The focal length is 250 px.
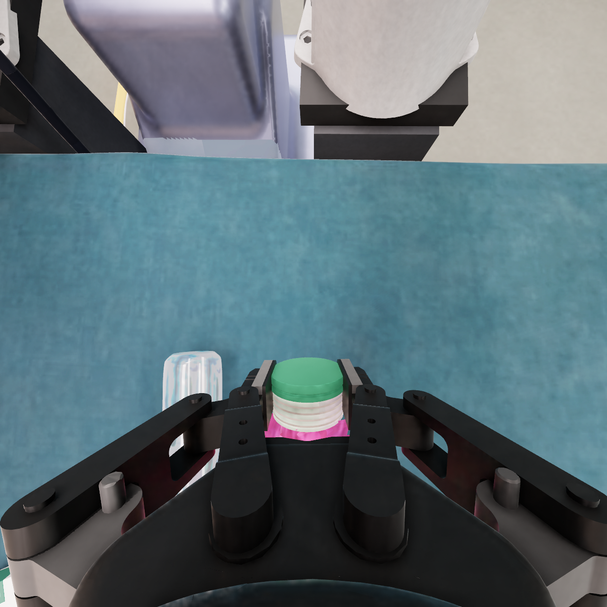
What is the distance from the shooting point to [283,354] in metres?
0.269

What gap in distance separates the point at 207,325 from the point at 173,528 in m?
0.236

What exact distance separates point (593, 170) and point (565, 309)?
0.154 metres

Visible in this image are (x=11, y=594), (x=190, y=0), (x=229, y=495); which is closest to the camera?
(x=229, y=495)

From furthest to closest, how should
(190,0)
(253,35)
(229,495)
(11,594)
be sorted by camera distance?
1. (253,35)
2. (190,0)
3. (11,594)
4. (229,495)

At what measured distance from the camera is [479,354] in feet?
0.857

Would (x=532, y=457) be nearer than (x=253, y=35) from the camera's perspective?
Yes

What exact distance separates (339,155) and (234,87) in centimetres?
19.5

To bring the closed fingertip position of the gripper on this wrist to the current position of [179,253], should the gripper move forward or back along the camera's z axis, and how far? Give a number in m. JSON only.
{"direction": "forward", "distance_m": 0.135}

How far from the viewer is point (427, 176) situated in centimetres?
27.8

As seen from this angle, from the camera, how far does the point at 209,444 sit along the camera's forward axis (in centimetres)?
10.0

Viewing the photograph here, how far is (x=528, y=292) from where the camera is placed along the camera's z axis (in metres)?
0.264

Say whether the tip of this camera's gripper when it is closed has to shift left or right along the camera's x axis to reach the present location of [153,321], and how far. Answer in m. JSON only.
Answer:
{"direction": "left", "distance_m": 0.166}

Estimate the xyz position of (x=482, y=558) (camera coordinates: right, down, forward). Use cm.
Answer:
(3.2, 4.6, 4.6)

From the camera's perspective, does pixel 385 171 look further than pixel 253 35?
No

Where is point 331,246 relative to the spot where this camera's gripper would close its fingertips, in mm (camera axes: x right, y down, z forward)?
(29, -106, 129)

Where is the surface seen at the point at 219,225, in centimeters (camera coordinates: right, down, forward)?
(-9.4, -8.8, 28.3)

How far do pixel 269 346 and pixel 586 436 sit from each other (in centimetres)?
32.9

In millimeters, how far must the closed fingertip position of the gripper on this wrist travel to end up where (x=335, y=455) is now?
76

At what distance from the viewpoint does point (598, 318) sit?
0.259 meters

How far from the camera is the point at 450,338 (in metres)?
0.264

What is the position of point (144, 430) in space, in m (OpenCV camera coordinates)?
(-0.052, 0.042, 0.083)

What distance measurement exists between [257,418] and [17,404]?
1.193ft

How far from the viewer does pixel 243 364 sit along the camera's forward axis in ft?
0.886

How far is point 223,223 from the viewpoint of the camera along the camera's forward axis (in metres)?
0.283

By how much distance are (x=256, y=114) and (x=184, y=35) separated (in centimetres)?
13.8
